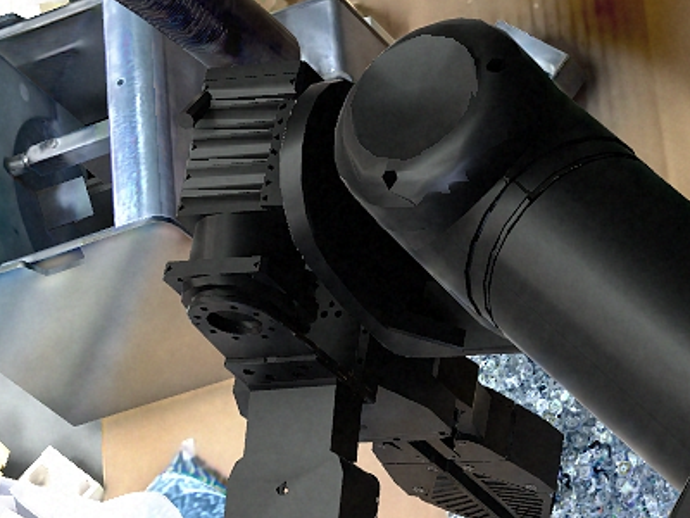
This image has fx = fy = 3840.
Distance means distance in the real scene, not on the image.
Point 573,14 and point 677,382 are 0.5 meters apart.
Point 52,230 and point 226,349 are 0.3 meters apart.
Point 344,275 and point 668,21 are 0.4 meters apart.
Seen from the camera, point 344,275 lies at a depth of 1.3 meters.
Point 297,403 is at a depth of 1.4 meters.
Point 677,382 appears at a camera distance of 1.2 meters.
